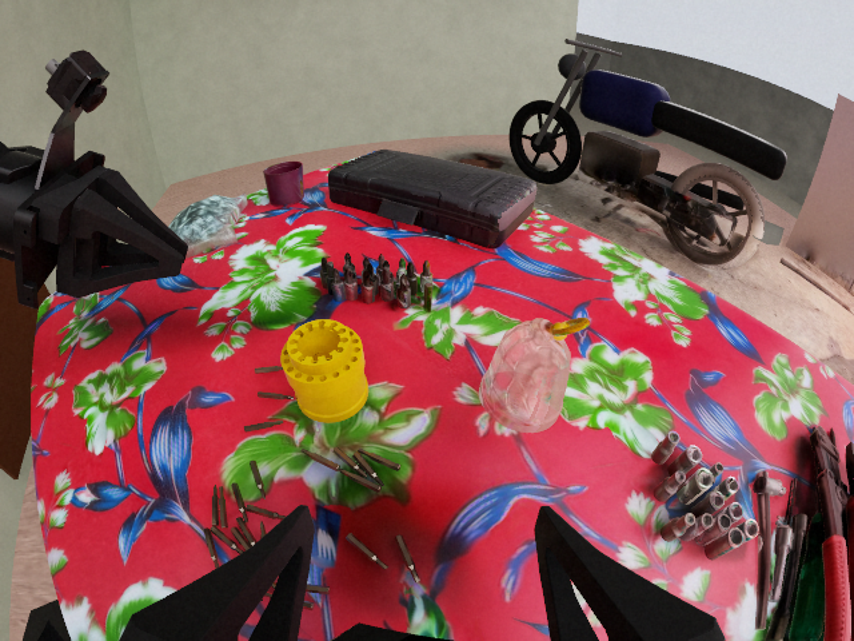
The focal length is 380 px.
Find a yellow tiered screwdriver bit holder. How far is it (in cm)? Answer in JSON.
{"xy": [328, 379], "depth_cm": 20.4}
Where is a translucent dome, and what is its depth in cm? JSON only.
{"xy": [537, 347], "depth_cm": 20.1}
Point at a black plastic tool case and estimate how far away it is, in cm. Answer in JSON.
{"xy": [503, 206], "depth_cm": 36.9}
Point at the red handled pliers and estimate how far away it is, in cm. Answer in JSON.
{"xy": [822, 450], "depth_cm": 16.6}
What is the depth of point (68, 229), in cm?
13.9
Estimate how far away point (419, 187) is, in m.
0.404
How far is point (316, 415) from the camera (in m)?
0.225
